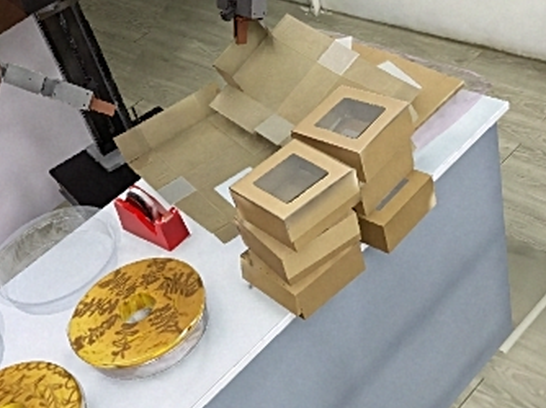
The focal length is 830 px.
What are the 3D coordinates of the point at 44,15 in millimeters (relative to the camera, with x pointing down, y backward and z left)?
(-557, -2489, 673)

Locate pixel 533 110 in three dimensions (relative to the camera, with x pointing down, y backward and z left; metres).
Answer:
(-0.355, -3.159, -0.988)

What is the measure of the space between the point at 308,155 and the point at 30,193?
2.064 m

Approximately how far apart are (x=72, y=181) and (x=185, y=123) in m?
0.873

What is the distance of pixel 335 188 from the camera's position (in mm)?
1470

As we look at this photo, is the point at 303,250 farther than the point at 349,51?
No

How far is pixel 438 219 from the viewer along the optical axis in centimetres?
189.5

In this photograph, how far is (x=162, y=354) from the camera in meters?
1.500

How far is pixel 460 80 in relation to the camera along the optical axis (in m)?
1.923

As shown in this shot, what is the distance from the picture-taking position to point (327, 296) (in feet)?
5.144

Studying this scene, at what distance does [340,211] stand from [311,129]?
7.50 inches

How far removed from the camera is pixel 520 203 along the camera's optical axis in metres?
2.808

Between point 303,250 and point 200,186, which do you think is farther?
point 200,186

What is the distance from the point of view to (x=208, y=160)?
78.78 inches

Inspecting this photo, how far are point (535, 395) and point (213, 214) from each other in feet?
3.480

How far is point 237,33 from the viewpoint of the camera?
201.1cm

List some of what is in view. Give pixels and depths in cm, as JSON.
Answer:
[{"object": "box", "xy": [332, 242], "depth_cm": 152.5}, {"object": "ring cake", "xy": [108, 341], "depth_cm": 154.0}]
